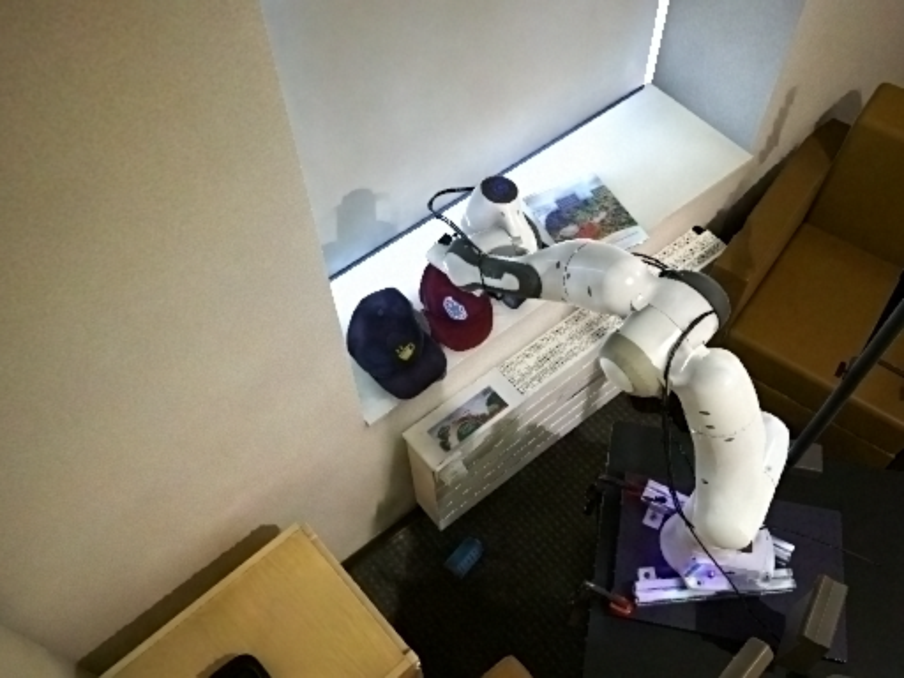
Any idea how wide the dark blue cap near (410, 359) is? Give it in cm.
17 cm.

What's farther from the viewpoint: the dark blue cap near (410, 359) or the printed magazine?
The printed magazine.

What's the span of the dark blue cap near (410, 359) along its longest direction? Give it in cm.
26 cm.

